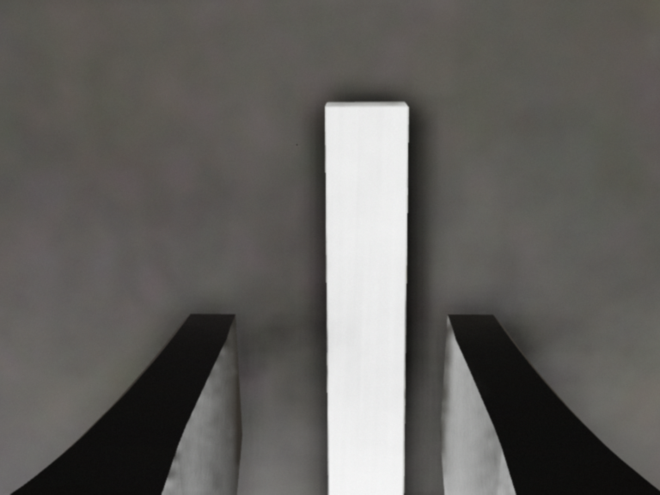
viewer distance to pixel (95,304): 14.6 cm
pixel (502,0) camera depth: 13.5 cm
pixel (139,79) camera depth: 13.8 cm
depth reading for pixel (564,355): 14.7 cm
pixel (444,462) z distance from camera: 13.5 cm
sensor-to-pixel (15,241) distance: 14.4 cm
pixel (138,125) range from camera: 14.0 cm
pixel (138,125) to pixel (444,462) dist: 6.2 cm
